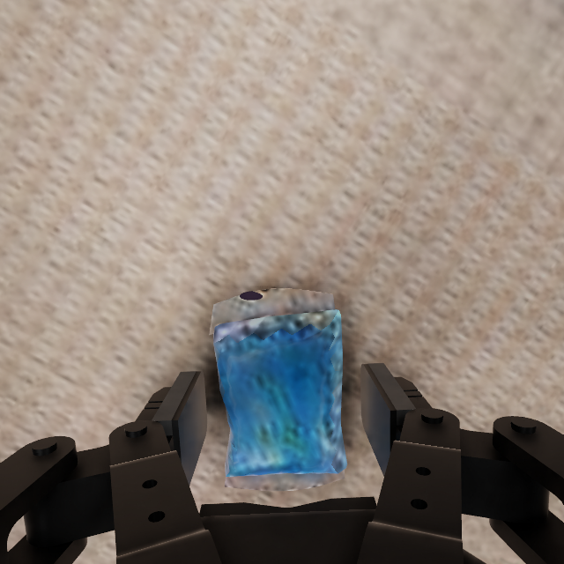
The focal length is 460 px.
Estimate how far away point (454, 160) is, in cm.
14.6
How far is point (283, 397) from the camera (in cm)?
14.2
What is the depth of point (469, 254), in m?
0.152
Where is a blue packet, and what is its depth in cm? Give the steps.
Position in the image: (278, 382)
Edge pixels: (220, 391), (341, 387)
Apparent span = sqrt((341 - 220)**2 + (391 - 387)**2) = 121 px
Actual span ~ 3.9 cm
Depth = focal length * actual span / apparent span = 460 * 3.9 / 121 = 14.8 cm
